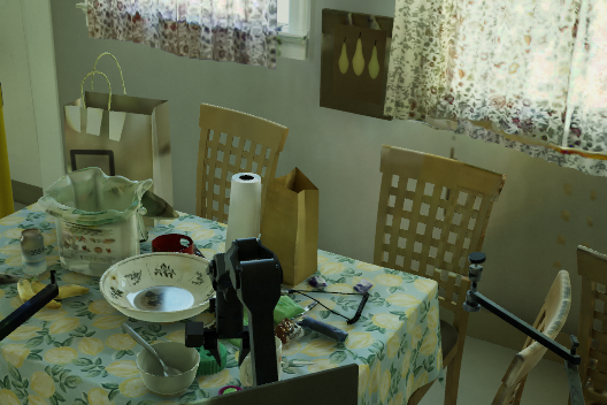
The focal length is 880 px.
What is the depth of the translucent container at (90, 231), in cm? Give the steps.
Physical span ≈ 31.9 cm
Opposite edges: (58, 248), (146, 179)
Span in pixels = √((146 - 58)² + (248 - 179)²) = 112 px
Depth = focal length · physical span / span in pixels = 880 · 31.9 / 112 = 250.6 cm
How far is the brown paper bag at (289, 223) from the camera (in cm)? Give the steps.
Physical span ≈ 31.5 cm
Opposite edges: (289, 172), (289, 286)
Span in pixels = 286 - 172 = 114 px
Depth = focal length · physical span / span in pixels = 880 · 31.5 / 114 = 243.2 cm
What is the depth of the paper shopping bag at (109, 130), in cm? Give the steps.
Physical span ≈ 32.8 cm
Opposite edges: (65, 133), (170, 128)
Span in pixels = √((170 - 65)² + (133 - 128)²) = 105 px
Depth = focal length · physical span / span in pixels = 880 · 32.8 / 105 = 274.9 cm
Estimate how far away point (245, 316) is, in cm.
223.3
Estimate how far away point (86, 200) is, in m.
2.533
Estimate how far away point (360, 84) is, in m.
3.462
